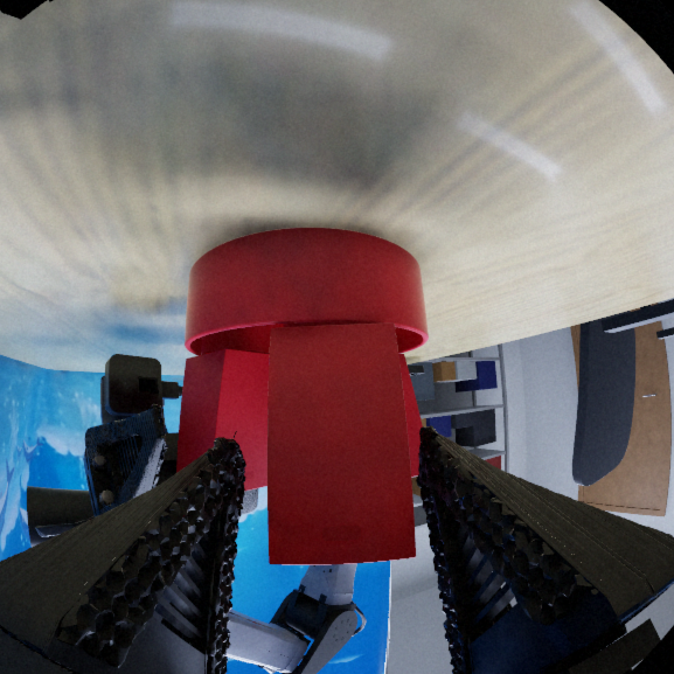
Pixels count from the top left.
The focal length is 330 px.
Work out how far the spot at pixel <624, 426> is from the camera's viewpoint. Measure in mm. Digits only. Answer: 791
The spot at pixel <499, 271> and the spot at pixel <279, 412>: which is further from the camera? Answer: spot at pixel <499, 271>
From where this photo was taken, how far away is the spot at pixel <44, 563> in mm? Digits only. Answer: 25
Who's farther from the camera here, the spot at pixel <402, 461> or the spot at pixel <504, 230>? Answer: spot at pixel <504, 230>
